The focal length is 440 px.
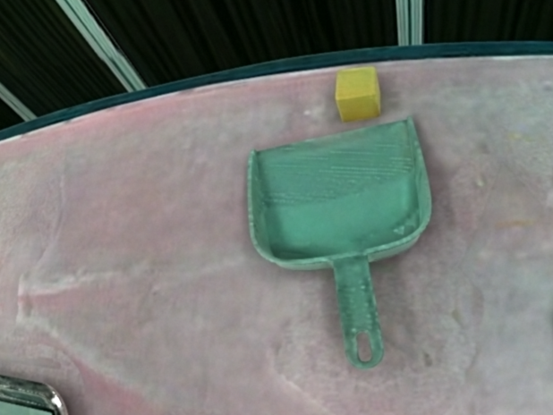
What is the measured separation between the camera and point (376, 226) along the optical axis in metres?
0.33

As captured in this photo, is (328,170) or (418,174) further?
(328,170)

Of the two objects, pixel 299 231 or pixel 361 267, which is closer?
pixel 361 267

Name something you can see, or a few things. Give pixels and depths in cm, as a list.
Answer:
- yellow cube (362,83): 36.1 cm
- green dustpan (319,188): 35.8 cm

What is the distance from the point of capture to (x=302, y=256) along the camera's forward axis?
33.6cm

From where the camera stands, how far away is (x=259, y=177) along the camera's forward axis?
376mm

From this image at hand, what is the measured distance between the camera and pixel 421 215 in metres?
0.32

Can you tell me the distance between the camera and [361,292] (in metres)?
0.28

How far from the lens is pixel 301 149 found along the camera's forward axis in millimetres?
380

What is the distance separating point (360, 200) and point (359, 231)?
26mm

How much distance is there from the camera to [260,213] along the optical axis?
13.86 inches

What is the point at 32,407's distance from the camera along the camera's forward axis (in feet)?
1.09

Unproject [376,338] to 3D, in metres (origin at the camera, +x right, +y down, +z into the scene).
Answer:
(0.063, 0.082, 0.262)

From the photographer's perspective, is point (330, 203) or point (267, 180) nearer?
point (330, 203)

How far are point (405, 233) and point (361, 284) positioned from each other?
65 millimetres

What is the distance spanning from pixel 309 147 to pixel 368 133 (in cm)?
5.3

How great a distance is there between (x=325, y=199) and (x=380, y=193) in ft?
0.15

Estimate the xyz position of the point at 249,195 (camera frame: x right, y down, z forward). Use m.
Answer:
(-0.022, -0.010, 0.345)
